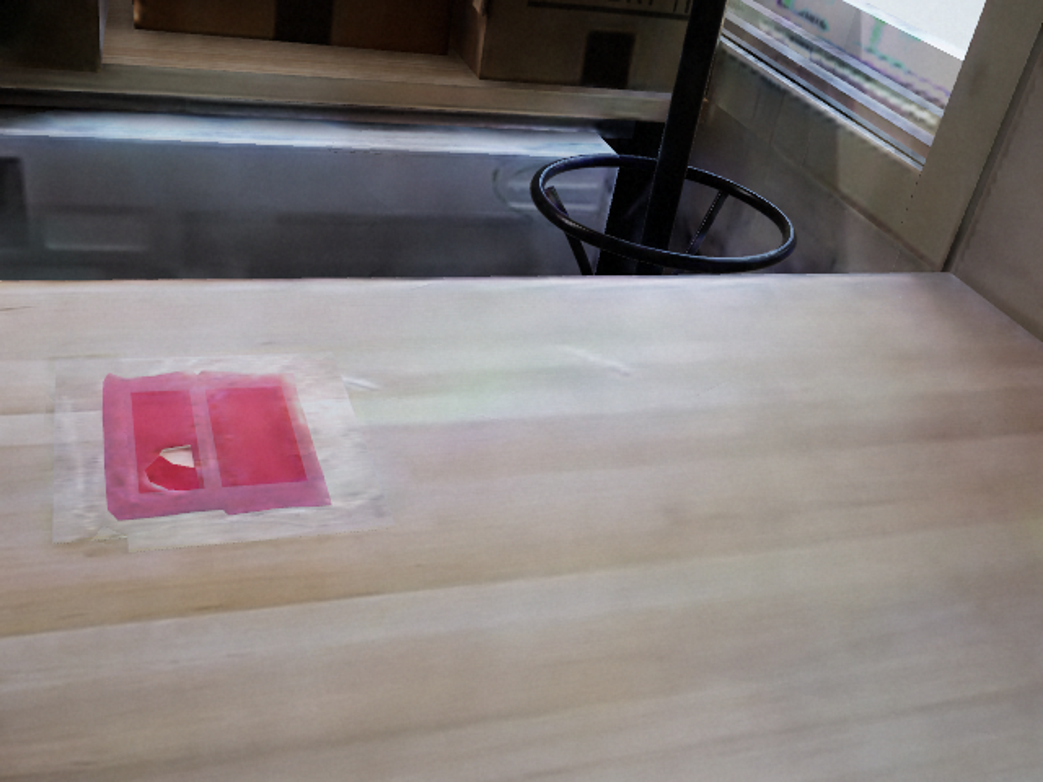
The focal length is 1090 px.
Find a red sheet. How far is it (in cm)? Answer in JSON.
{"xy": [290, 450], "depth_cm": 72.5}
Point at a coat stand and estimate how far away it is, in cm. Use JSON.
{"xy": [675, 134], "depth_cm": 124.3}
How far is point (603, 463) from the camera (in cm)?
77.5
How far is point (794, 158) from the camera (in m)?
1.44
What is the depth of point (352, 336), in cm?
86.7
